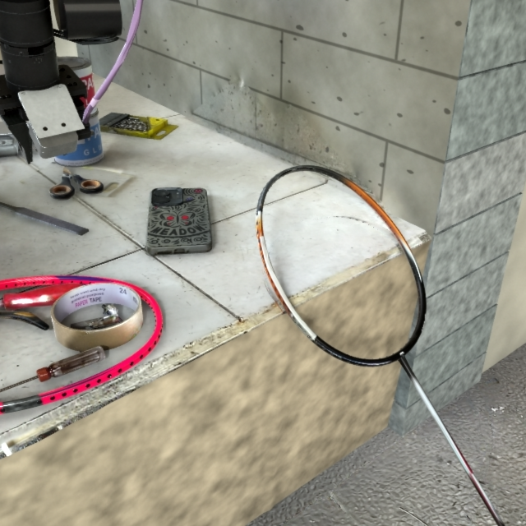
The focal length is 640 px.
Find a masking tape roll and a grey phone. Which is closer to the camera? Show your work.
Masking tape roll: at (132, 324), depth ≈ 61.0 cm
Grey phone: at (190, 209), depth ≈ 82.8 cm
Depths: 61.0 < 82.8
Answer: masking tape roll
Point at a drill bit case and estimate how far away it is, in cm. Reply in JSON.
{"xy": [114, 125], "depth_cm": 109.6}
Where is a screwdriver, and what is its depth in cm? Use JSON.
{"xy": [68, 362], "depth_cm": 56.5}
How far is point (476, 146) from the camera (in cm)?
80.8
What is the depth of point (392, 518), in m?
0.871
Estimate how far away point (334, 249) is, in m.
0.778
